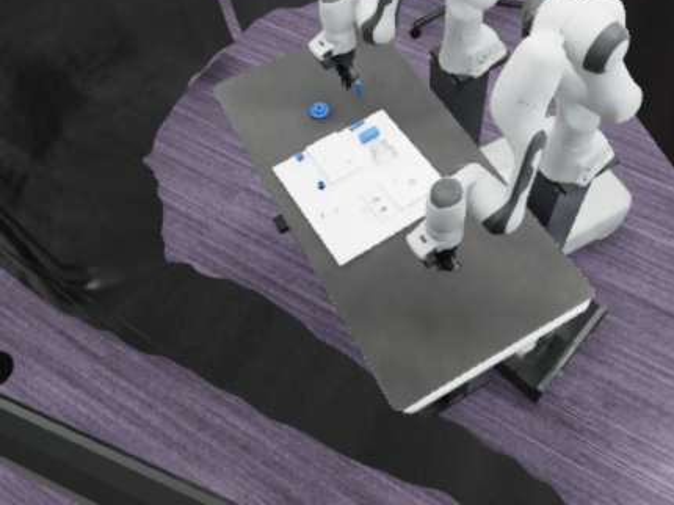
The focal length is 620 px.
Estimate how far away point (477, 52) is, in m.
1.907
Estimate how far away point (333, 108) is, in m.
1.916
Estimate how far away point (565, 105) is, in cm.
153.4
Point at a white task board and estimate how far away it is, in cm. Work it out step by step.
Pixel: (367, 181)
Edges: (306, 217), (416, 150)
Apparent size = √((416 − 306)² + (217 − 150)²) = 129 px
Physical size ≈ 38.2 cm
Distance from the camera = focal length × physical size ÷ apparent size = 620 × 38.2 ÷ 129 = 183.6 cm
